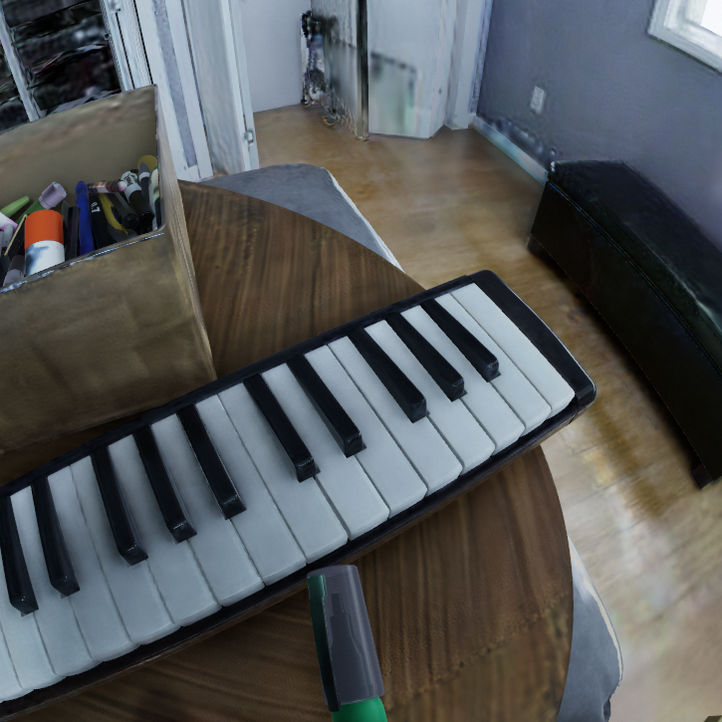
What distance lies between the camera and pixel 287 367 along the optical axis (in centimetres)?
21.2

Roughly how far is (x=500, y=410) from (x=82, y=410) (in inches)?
8.44

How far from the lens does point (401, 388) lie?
0.202 meters

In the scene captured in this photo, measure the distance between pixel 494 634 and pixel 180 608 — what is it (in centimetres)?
13.7

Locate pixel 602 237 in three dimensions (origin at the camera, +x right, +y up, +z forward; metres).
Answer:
(0.841, 0.444, 1.446)

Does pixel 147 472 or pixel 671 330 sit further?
pixel 671 330

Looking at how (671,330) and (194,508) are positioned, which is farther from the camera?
(671,330)

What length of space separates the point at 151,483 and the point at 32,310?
0.297 feet

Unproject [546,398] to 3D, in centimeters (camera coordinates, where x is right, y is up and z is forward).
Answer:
(8.9, -1.7, 21.3)

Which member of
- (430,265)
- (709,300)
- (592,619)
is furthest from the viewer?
(430,265)

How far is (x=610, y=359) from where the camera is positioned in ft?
5.051

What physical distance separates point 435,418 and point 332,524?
65mm

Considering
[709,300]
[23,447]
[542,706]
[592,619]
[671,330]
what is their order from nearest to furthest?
1. [542,706]
2. [23,447]
3. [592,619]
4. [709,300]
5. [671,330]

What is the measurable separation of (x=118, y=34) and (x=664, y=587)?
2.583m

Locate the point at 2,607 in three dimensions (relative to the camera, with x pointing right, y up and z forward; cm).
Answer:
(-14.8, -9.8, 13.2)

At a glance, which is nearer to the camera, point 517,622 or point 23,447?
point 517,622

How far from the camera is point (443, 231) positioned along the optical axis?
193.4 centimetres

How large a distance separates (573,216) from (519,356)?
5.264 feet

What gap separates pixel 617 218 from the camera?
53.43 inches

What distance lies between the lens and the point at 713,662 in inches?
34.71

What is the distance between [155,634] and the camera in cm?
13.9

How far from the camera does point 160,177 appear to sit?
196 millimetres

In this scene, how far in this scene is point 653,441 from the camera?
1335 millimetres
